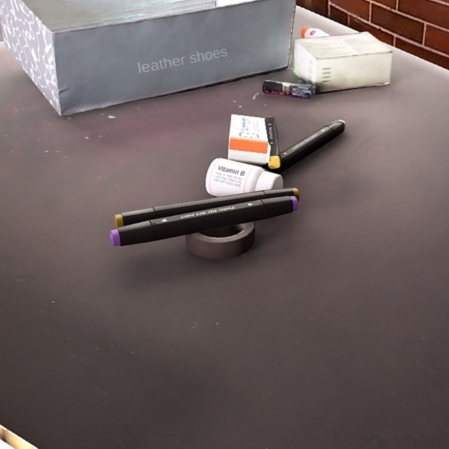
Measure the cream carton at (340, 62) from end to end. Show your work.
True size ≈ 12.5 cm
Endpoints: (294, 68), (392, 57)
Size in pixels = √((392 − 294)² + (68 − 57)²) = 99 px
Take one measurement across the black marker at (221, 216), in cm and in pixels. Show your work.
True size ≈ 15.1 cm
Endpoints: (111, 238), (298, 201)
Size in pixels = √((298 − 111)² + (238 − 201)²) = 191 px
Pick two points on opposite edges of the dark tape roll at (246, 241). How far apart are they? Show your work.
True size ≈ 5.2 cm
Endpoints: (189, 250), (254, 237)
Size in pixels = √((254 − 189)² + (250 − 237)²) = 66 px
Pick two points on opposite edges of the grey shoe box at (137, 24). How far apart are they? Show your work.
True size ≈ 34.9 cm
Endpoints: (4, 44), (296, 1)
Size in pixels = √((296 − 4)² + (44 − 1)²) = 295 px
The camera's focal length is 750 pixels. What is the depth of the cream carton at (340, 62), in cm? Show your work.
Distance = focal length × true size / size in pixels = 750 × 12.5 / 99 = 94.7 cm
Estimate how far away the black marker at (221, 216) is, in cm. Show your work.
Distance = focal length × true size / size in pixels = 750 × 15.1 / 191 = 59.3 cm
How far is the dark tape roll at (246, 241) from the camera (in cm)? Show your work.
Distance = focal length × true size / size in pixels = 750 × 5.2 / 66 = 59.1 cm
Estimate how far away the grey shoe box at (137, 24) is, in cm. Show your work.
Distance = focal length × true size / size in pixels = 750 × 34.9 / 295 = 88.7 cm
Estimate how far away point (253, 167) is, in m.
0.650
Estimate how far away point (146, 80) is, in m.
0.843
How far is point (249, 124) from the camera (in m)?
0.737
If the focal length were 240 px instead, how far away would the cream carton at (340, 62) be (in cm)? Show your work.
Distance = focal length × true size / size in pixels = 240 × 12.5 / 99 = 30.3 cm
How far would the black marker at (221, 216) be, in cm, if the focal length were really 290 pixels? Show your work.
Distance = focal length × true size / size in pixels = 290 × 15.1 / 191 = 22.9 cm
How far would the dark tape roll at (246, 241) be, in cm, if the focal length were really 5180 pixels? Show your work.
Distance = focal length × true size / size in pixels = 5180 × 5.2 / 66 = 408.1 cm
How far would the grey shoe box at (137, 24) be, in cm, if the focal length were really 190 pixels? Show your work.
Distance = focal length × true size / size in pixels = 190 × 34.9 / 295 = 22.5 cm
